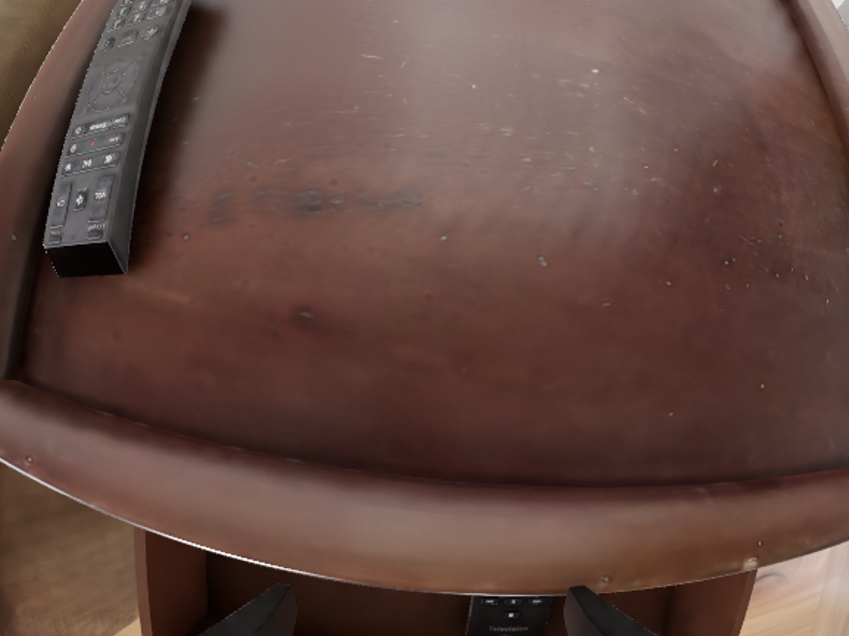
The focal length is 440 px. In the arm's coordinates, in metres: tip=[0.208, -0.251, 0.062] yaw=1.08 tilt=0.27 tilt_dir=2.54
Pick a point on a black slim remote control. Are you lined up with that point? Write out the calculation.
Black slim remote control: pixel (118, 146)
Spot straight below the gripper: (428, 584)
Gap right in the picture ≈ -0.129 m
Gap up in the picture ≈ 0.148 m
Picture right, in the arm's axes = (cos(yaw), sin(yaw)) = (cos(1.08), sin(1.08)) = (0.471, 0.882)
Picture up, in the arm's axes = (-sin(yaw), cos(yaw)) = (-0.882, 0.471)
Move = gap right · picture right + gap up · picture up = -0.129 · (0.471, 0.882) + 0.148 · (-0.882, 0.471) = (-0.191, -0.044) m
Target = tip + move = (0.208, -0.251) + (-0.191, -0.044) = (0.017, -0.295) m
Length of the move = √((-0.191)² + (-0.044)²) = 0.196 m
Lined up (within 0.02 m)? 0.196 ≥ 0.02, so no
